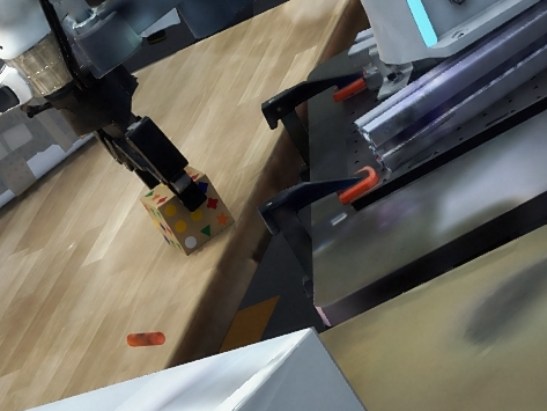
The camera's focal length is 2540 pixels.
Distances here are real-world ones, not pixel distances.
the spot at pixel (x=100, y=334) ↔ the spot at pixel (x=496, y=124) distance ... 0.42 metres.
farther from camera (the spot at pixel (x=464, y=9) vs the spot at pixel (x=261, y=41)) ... The spot at pixel (x=261, y=41).
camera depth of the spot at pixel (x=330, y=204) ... 2.28 metres.
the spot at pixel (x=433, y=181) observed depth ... 2.19 metres.
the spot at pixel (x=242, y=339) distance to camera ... 4.15 metres.
